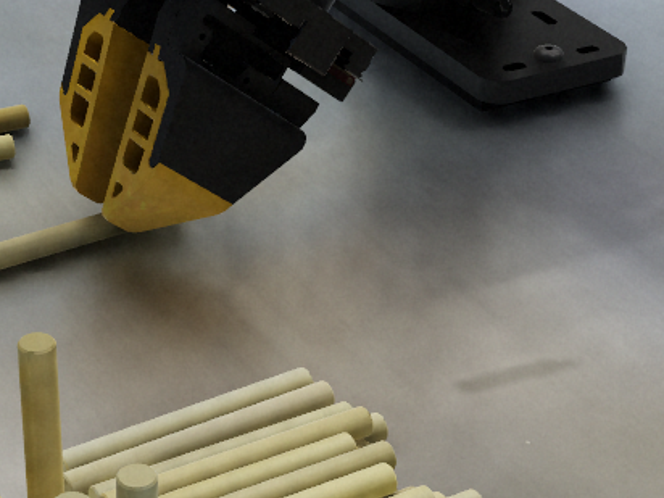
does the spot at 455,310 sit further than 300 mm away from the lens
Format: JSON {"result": true}
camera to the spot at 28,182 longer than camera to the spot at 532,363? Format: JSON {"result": true}
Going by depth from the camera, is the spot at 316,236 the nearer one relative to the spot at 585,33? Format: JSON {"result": true}
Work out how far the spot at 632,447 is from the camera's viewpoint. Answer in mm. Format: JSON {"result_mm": 642}
